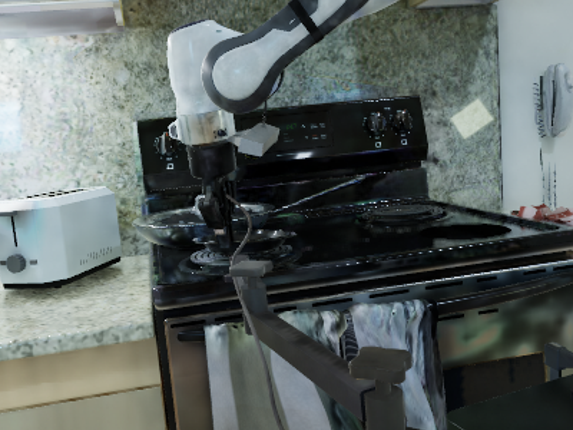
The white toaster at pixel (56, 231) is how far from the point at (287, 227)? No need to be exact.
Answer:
52 centimetres
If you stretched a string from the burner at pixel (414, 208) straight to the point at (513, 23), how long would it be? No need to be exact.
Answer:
74 centimetres
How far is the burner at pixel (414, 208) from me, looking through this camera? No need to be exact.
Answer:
135 centimetres
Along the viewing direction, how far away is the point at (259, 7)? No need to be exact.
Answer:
151 centimetres
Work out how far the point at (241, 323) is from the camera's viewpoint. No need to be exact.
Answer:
90 centimetres
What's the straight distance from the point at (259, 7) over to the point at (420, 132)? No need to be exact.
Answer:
53 centimetres
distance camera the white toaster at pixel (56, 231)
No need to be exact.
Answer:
117 centimetres
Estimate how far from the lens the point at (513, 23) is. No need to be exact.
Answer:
171 centimetres
